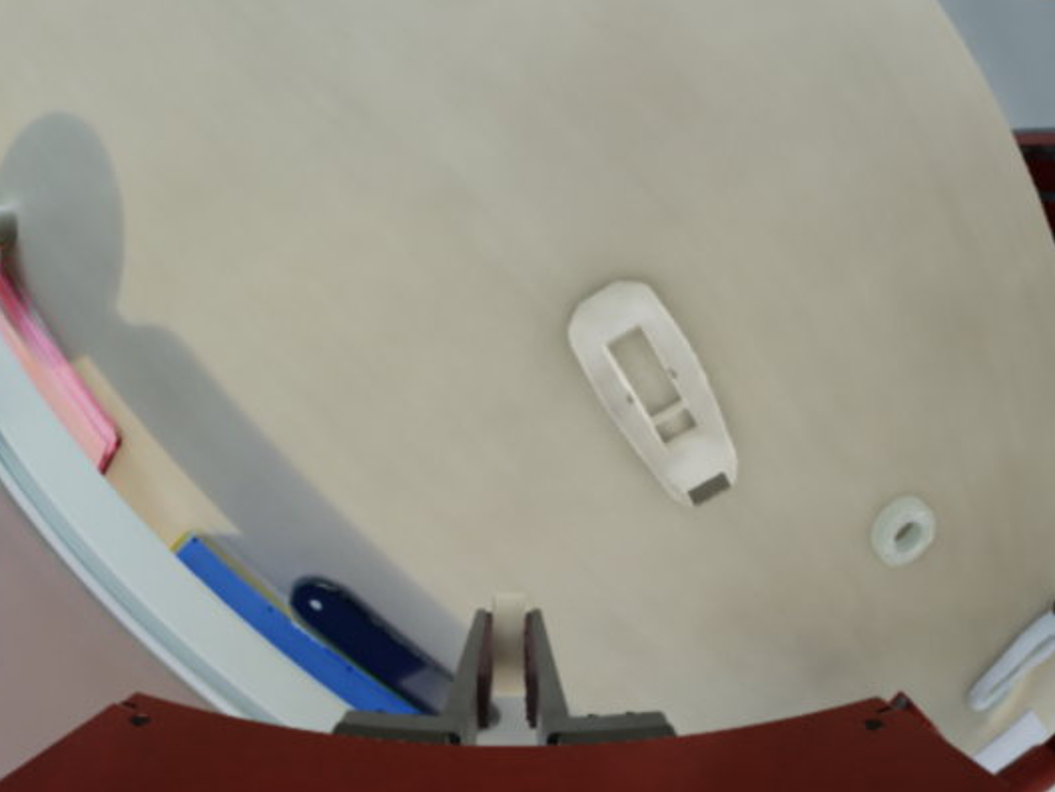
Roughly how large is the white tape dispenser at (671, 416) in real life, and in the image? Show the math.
Physical size ~ 11.6 cm
Opposite edges: (597, 293), (718, 494)
Size in the image = sqrt((718 - 597)**2 + (494 - 293)**2) = 235 px
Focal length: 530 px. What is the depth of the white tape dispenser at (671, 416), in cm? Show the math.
Depth = focal length * physical size / size in the image = 530 * 11.6 / 235 = 26.2 cm
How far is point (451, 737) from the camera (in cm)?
9.2
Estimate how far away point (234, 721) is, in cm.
8.2
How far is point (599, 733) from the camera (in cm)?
9.1
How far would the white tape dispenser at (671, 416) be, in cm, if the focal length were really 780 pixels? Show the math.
Depth = focal length * physical size / size in the image = 780 * 11.6 / 235 = 38.5 cm
